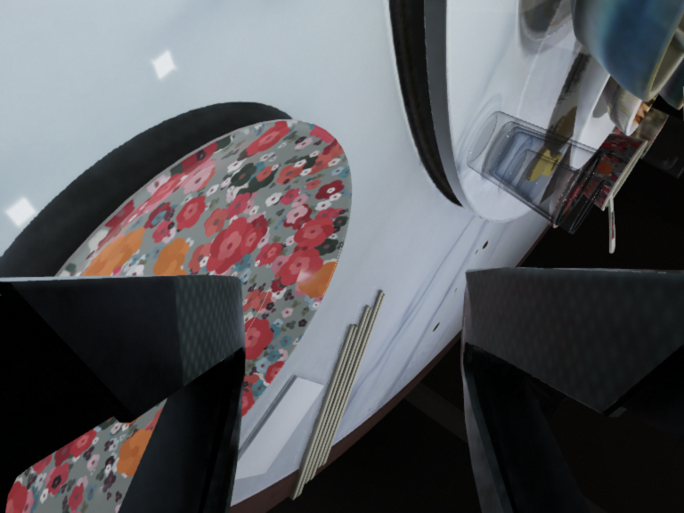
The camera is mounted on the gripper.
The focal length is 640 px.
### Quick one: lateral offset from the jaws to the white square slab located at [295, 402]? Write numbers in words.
four centimetres left

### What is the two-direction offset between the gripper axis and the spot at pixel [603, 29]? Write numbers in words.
fourteen centimetres right, then four centimetres up

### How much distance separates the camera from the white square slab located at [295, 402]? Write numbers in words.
fifty-one centimetres

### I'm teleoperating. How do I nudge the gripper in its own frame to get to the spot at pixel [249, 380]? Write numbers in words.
five centimetres left, then fifteen centimetres down, then twenty-five centimetres forward

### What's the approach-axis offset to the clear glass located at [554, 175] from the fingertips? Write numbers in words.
thirty-one centimetres

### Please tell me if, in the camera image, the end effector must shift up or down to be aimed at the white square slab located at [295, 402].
down

